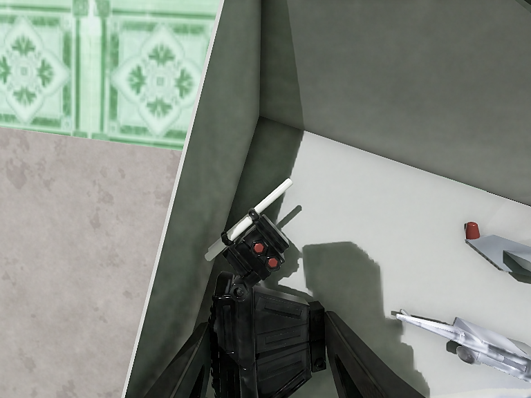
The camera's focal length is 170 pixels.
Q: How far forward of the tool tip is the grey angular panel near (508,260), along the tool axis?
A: 0.4 inches
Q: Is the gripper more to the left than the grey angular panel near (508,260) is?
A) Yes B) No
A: A) Yes
